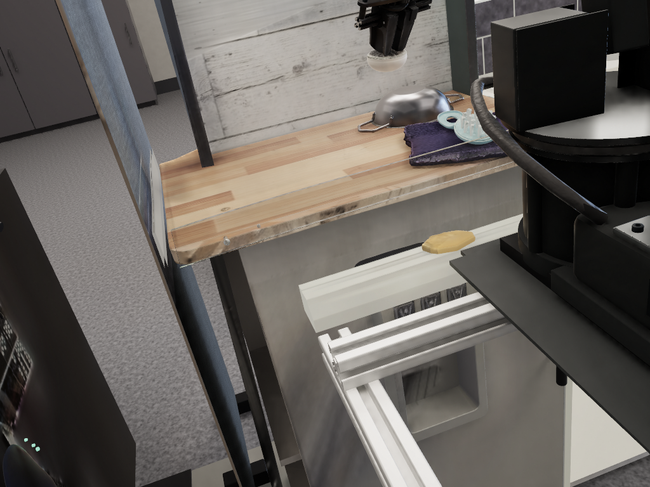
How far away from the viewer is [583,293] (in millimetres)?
268

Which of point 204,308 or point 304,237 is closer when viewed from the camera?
point 304,237

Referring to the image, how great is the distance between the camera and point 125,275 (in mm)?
1794

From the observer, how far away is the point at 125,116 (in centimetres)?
67.0

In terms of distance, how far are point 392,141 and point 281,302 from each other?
0.696ft

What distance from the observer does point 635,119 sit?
9.98 inches

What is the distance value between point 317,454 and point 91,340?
1.065m

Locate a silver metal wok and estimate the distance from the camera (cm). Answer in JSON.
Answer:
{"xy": [409, 97], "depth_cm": 63.8}

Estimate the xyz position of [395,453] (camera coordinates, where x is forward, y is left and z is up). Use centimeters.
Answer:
(26.5, -3.3, -9.9)

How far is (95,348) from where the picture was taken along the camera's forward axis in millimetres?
1456

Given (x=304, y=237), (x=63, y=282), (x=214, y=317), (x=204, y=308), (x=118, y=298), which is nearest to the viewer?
(x=304, y=237)

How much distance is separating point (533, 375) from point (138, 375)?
95.8 cm

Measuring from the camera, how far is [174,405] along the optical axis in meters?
1.205

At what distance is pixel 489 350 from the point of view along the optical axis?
24.69 inches

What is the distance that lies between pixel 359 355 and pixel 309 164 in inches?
12.87

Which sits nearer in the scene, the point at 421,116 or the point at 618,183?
the point at 618,183

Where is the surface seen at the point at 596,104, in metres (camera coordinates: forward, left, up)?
(0.265, -0.127, 0.065)

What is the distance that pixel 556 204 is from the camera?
11.09 inches
